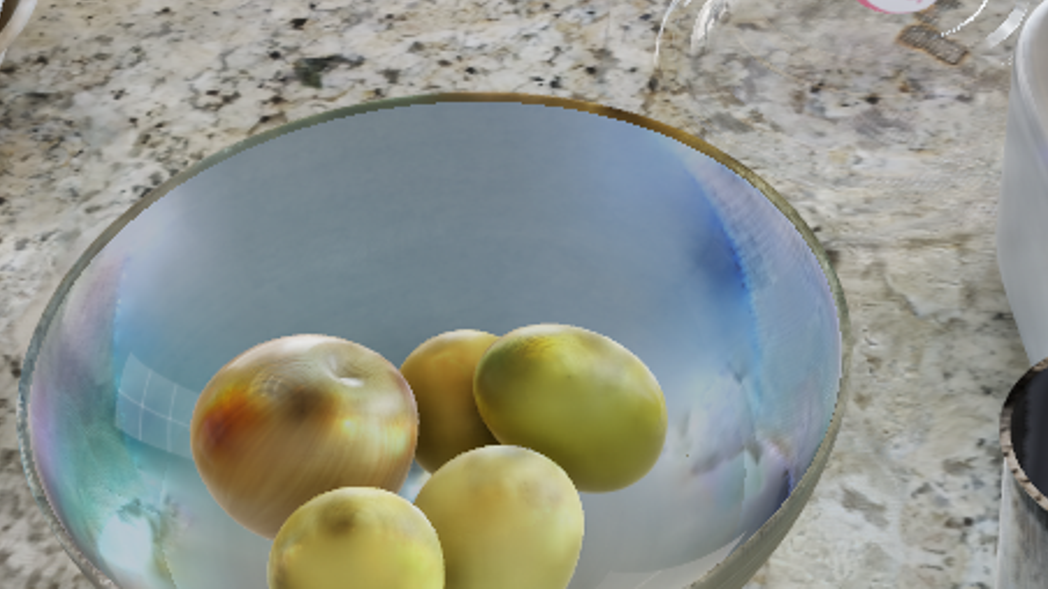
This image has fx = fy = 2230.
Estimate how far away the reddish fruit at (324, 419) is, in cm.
80.6
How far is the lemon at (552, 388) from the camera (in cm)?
83.9
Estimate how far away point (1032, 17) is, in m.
0.88
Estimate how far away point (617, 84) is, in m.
1.07
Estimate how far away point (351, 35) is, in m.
1.12
